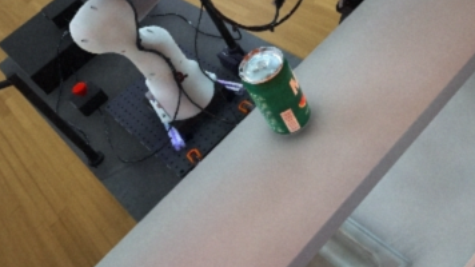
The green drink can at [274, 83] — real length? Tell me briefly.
Approximately 111 millimeters.
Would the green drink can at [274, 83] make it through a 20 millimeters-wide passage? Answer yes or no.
No
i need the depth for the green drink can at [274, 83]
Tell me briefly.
It's about 639 millimeters away.
